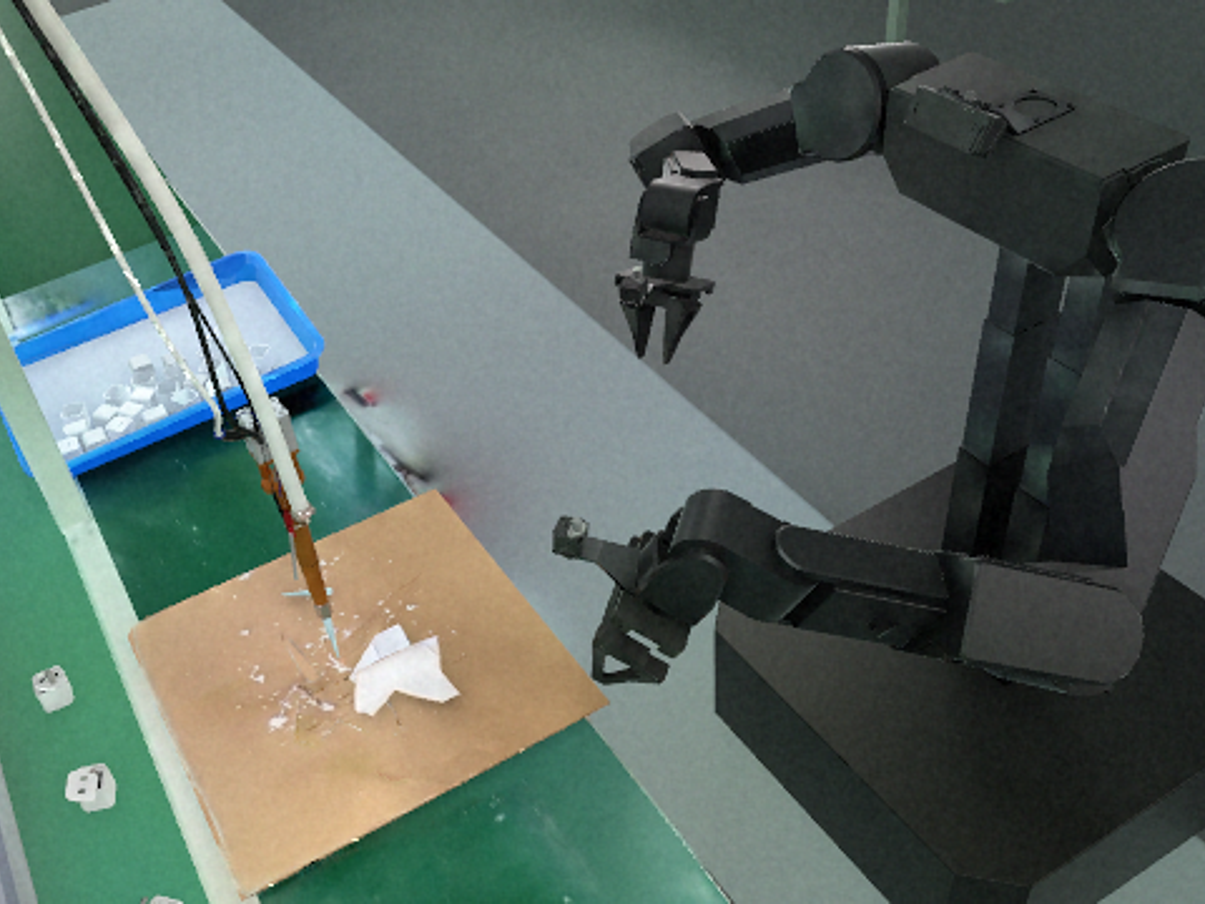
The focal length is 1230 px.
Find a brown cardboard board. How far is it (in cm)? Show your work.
Location: (289, 686)
Edge pixels: (183, 765), (514, 587)
Apparent span = √((514 - 183)² + (765 - 587)²) = 376 px
Physical span ≈ 38.9 cm
Depth = focal length · physical span / apparent span = 1230 · 38.9 / 376 = 127.3 cm
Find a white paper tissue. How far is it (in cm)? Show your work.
Location: (415, 679)
Edge pixels: (354, 701), (441, 667)
Apparent span = √((441 - 354)² + (701 - 667)²) = 93 px
Physical span ≈ 9.5 cm
Depth = focal length · physical span / apparent span = 1230 · 9.5 / 93 = 125.6 cm
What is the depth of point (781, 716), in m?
1.790
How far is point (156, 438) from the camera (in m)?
1.610
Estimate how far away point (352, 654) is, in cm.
129.2
